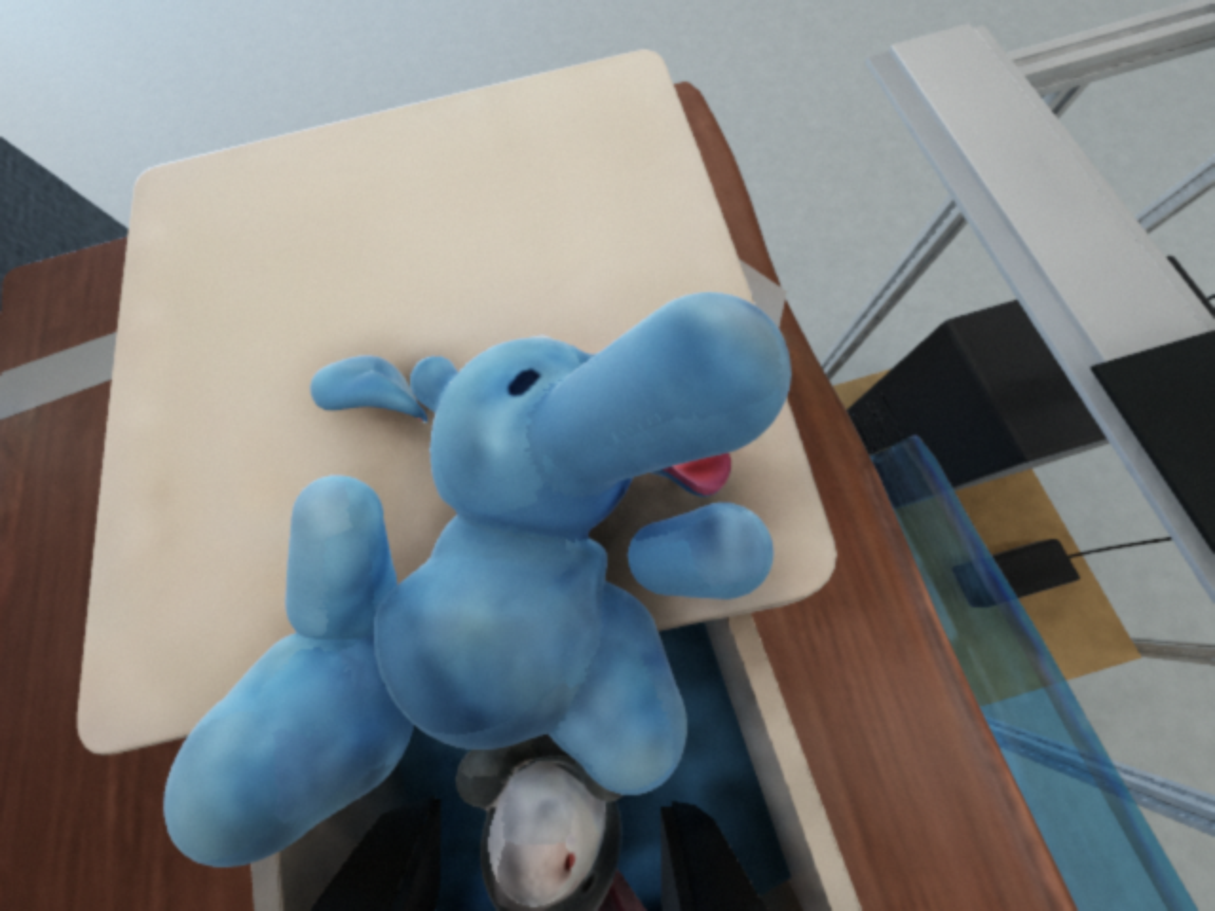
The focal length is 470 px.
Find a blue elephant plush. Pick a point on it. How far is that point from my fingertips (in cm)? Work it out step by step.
Where the fingertips would meet: pixel (554, 845), depth ≈ 11.2 cm
Blue elephant plush: pixel (566, 640), depth ≈ 6.3 cm
Forward = object depth - fingertip depth = 6.3 - 11.2 = -4.9 cm
Right of the fingertips ≈ 0.7 cm
Down from the fingertips ≈ -6.9 cm
Straight-line distance = sqrt(forward^2 + right^2 + down^2) = sqrt((-4.9)^2 + 0.7^2 + (-6.9)^2) = 8.5 cm
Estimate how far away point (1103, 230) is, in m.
0.213
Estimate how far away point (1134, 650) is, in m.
0.647
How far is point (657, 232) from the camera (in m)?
0.112
